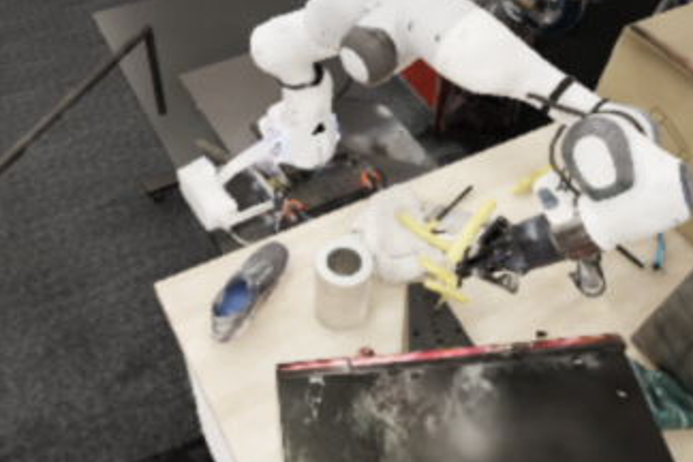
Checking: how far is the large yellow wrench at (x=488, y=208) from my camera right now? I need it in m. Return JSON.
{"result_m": 1.01}

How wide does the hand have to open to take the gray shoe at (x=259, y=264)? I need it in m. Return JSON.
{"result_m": 0.08}

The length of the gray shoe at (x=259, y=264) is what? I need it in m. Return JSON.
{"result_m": 0.23}

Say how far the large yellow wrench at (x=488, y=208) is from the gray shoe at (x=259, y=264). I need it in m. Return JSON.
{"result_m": 0.47}

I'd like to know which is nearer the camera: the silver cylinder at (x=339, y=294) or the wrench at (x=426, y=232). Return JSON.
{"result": "silver cylinder"}

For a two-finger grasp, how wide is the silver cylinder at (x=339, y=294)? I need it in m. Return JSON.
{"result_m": 0.10}

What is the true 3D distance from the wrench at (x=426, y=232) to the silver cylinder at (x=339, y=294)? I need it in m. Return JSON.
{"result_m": 0.29}

